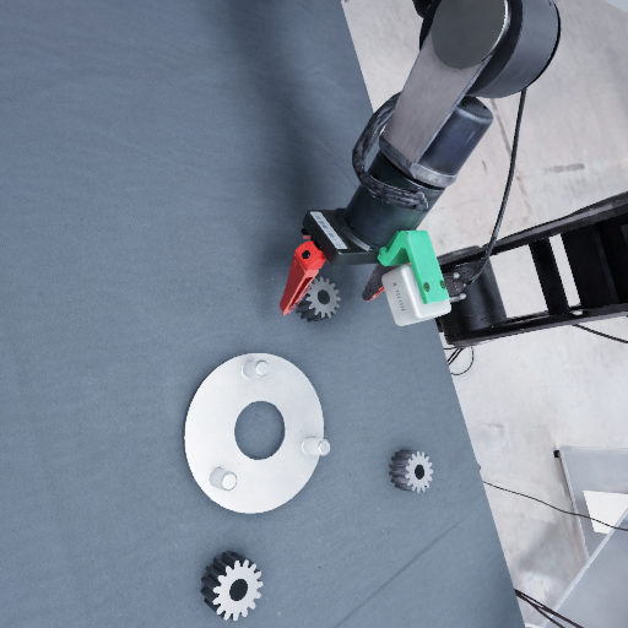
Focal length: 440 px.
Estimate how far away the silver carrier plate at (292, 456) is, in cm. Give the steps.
Actual size ≈ 13.7 cm
Edge pixels: (198, 487), (307, 378)
Size in pixels = √((307 − 198)² + (487 − 378)²) = 154 px
Distance from the camera = focal length × actual size / size in pixels = 440 × 13.7 / 154 = 39.1 cm
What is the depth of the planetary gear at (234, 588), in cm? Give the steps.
Actual size ≈ 4.5 cm
Edge pixels: (210, 566), (254, 605)
Size in pixels = √((254 − 210)² + (605 − 566)²) = 59 px
Distance from the camera = focal length × actual size / size in pixels = 440 × 4.5 / 59 = 33.6 cm
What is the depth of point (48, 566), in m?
0.296
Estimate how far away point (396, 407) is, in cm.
50.1
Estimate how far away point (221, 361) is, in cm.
39.2
